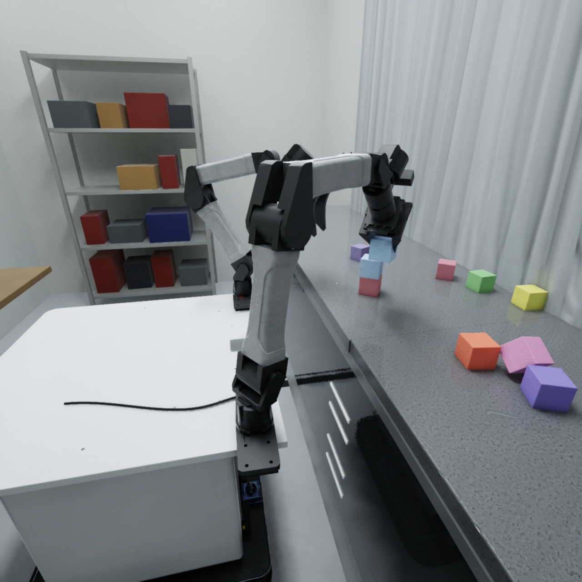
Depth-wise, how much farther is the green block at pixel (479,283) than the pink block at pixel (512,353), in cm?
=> 35.8
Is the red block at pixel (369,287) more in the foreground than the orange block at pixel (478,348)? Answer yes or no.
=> no
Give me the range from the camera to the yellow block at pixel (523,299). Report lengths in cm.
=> 89.2
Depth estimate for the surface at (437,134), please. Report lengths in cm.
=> 130.5
